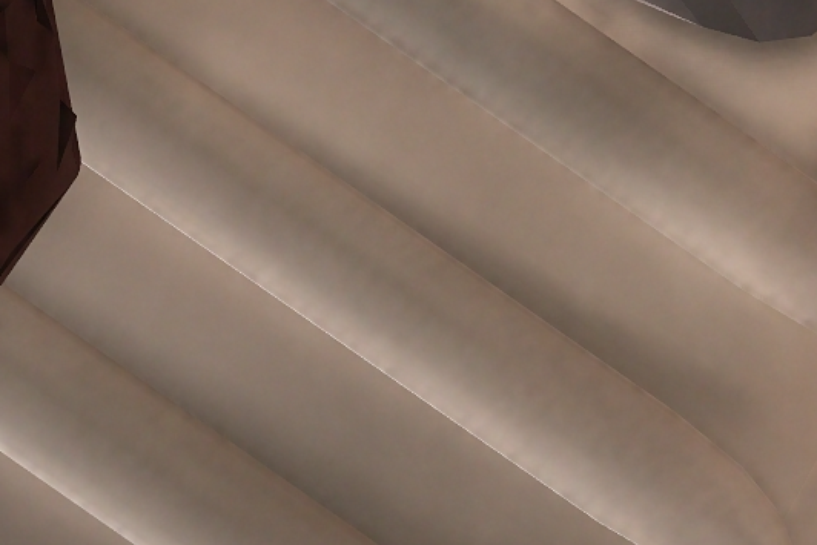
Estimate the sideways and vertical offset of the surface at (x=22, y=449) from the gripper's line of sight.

5.1cm left and 5.1cm down

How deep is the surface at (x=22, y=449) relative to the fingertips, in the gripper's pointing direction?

2.0cm

